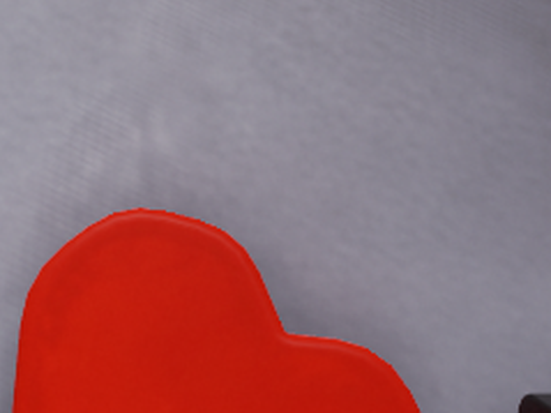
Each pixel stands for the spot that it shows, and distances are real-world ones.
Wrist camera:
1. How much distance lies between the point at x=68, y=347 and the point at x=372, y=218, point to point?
The distance is about 5.2 cm.
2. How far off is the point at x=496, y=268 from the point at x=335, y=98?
Approximately 3.5 cm.
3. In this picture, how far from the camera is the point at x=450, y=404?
The camera is 14.0 cm from the point at x=450, y=404.
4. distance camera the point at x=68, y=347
Estimated at 11.7 cm.
